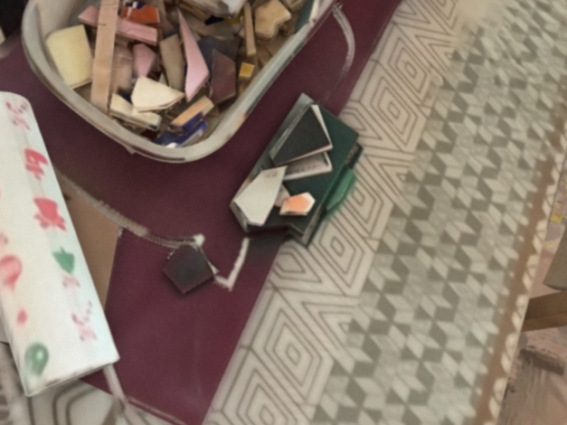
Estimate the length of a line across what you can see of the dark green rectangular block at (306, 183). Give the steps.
Actual span ≈ 8.3 cm
Opposite edges: (262, 154), (336, 203)
Span in the image = √((336 - 262)² + (203 - 154)²) = 89 px
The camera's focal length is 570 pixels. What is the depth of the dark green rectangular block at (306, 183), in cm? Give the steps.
Distance from the camera = focal length × actual span / span in the image = 570 × 8.3 / 89 = 53.2 cm
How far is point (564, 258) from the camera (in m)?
0.735
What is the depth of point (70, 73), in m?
0.470
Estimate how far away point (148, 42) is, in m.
0.499
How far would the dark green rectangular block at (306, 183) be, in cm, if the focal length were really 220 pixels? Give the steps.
Distance from the camera = focal length × actual span / span in the image = 220 × 8.3 / 89 = 20.5 cm
